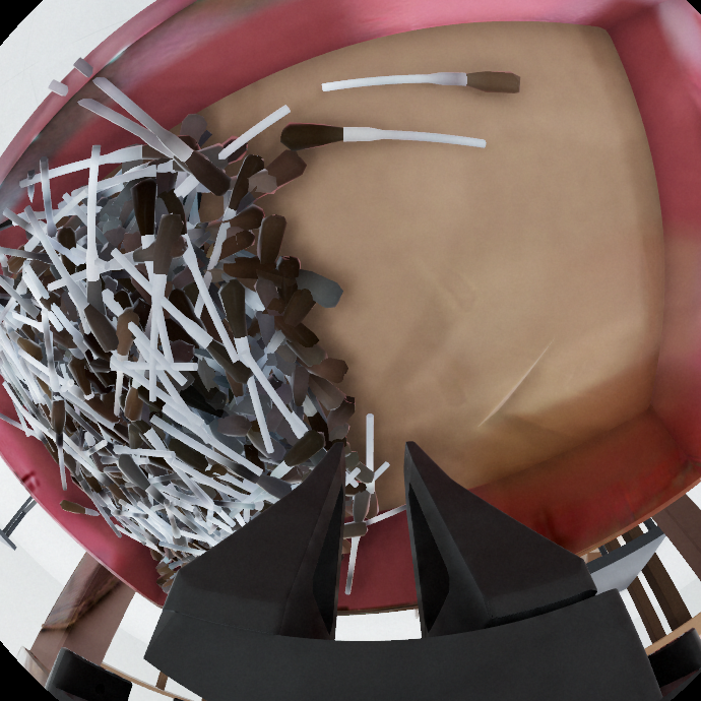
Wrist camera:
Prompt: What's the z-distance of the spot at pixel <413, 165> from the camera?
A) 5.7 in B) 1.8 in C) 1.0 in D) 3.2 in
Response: D)

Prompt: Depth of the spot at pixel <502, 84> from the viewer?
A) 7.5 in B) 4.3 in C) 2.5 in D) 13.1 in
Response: C)

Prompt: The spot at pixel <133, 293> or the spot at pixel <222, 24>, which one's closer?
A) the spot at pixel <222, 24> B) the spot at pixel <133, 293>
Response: A)

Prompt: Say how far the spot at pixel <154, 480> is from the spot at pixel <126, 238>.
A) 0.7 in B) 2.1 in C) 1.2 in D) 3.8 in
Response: D)

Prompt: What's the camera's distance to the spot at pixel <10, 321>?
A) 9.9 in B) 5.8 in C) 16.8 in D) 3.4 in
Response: D)

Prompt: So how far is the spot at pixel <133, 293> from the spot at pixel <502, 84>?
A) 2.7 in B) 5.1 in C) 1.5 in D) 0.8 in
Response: B)

